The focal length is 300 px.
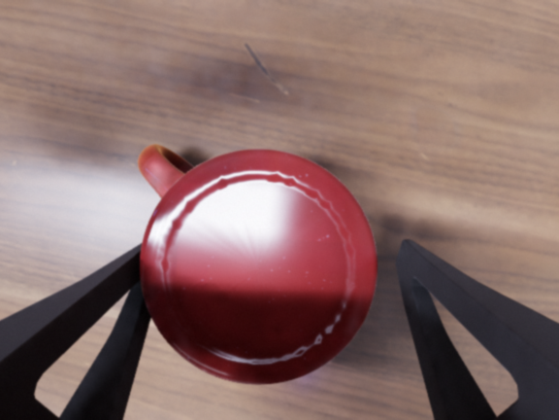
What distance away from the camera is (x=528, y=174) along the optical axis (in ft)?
0.581

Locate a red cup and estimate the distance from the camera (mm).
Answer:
[293,274], 101 mm

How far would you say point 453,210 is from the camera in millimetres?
178

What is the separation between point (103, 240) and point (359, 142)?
165 millimetres

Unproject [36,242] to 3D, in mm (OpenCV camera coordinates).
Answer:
(-146, 20, 179)

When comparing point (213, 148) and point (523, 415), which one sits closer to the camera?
point (523, 415)

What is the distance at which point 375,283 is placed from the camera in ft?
0.330

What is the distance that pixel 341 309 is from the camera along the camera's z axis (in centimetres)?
10.0

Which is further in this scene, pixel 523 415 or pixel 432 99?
pixel 432 99

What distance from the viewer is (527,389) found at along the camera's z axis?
0.059 metres

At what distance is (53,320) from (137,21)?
6.84 inches

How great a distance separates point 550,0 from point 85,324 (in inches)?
10.89

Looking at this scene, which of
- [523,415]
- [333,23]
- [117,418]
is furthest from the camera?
[333,23]

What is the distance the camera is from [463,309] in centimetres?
7.8

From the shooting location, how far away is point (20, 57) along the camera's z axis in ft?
0.570

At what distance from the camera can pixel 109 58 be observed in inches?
6.84

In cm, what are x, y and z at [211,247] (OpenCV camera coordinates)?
(-2.3, 1.3, 10.0)

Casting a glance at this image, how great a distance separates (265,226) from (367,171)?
0.101m
